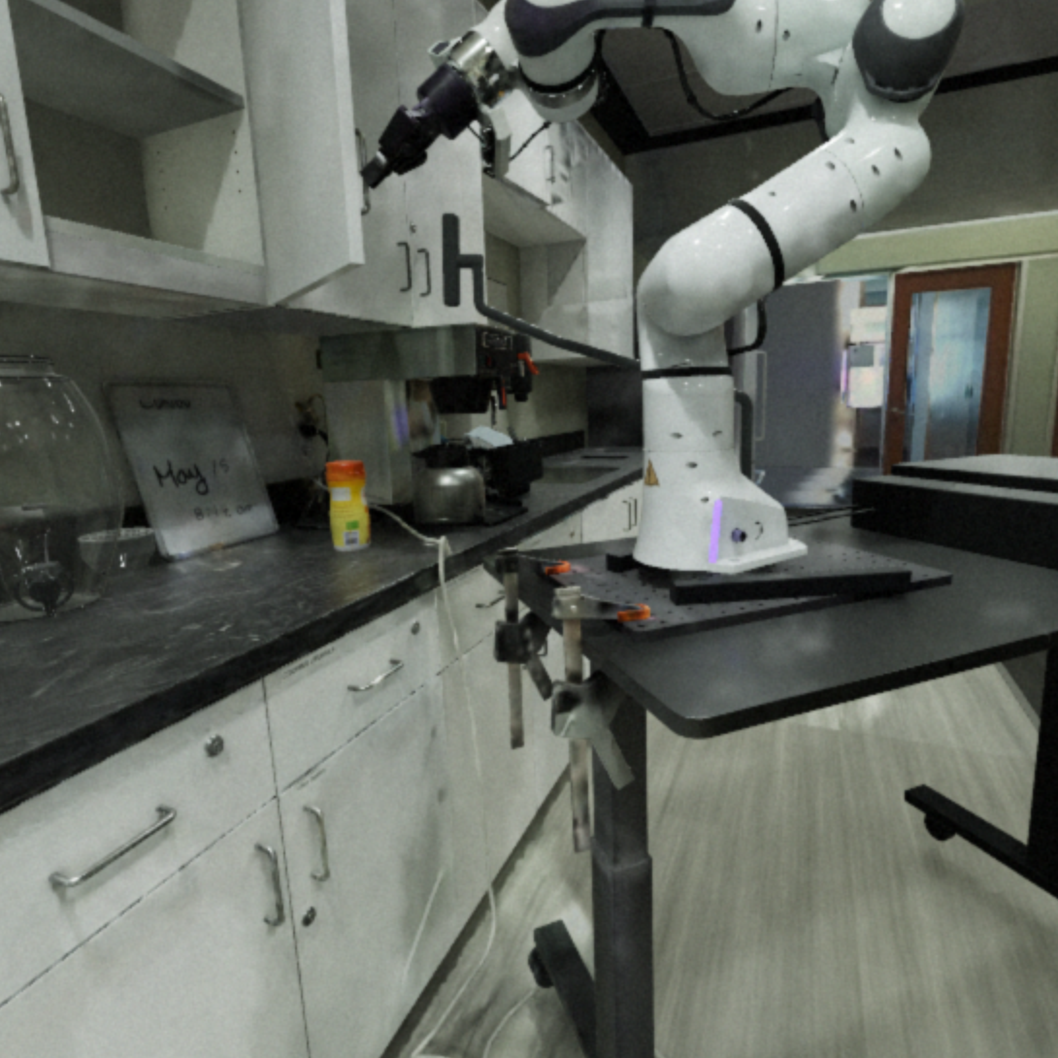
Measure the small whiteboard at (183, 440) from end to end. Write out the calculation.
Real size ≈ 35.6 cm
Edges: (163, 380), (222, 549)
Apparent size = sqrt((222 - 163)^2 + (549 - 380)^2) = 179 px
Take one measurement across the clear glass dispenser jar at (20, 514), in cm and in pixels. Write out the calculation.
Real size ≈ 35.9 cm
Edges: (20, 355), (20, 621)
Apparent size = 621 - 355 = 266 px
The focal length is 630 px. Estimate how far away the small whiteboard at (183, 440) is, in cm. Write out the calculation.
Depth = focal length * real size / apparent size = 630 * 35.6 / 179 = 125.3 cm
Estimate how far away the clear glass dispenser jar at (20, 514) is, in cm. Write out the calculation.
Depth = focal length * real size / apparent size = 630 * 35.9 / 266 = 85.0 cm
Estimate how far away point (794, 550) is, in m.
0.789
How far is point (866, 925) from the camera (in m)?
1.308
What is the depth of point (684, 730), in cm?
49.5
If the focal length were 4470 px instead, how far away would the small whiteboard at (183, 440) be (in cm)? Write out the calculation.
Depth = focal length * real size / apparent size = 4470 * 35.6 / 179 = 889.0 cm
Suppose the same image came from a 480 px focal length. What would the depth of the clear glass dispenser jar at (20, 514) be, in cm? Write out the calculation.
Depth = focal length * real size / apparent size = 480 * 35.9 / 266 = 64.8 cm
